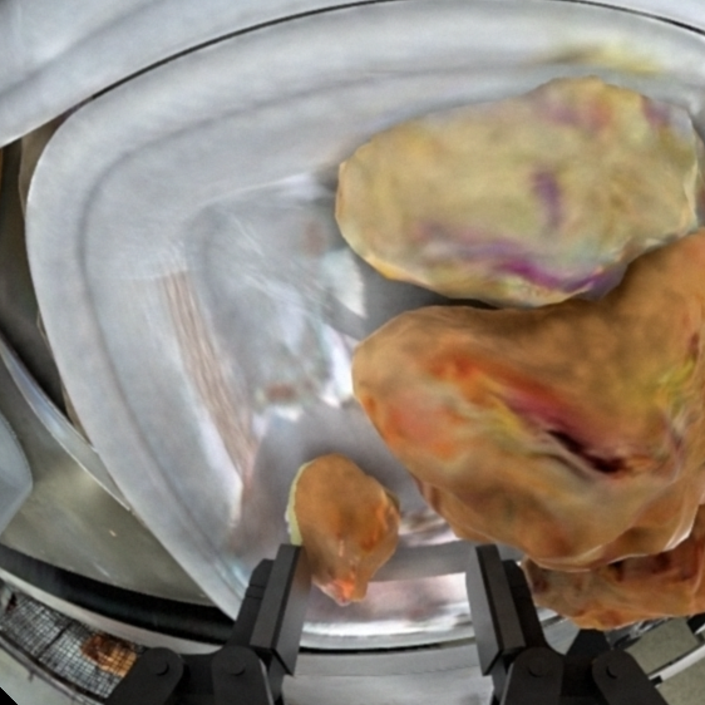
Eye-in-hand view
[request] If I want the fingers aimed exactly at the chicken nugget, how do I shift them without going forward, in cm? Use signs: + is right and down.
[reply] (-1.5, -1.8)
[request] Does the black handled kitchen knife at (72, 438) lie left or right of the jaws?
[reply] left
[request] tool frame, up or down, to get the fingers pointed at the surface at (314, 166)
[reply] up
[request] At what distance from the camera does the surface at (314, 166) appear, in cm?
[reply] 7.8
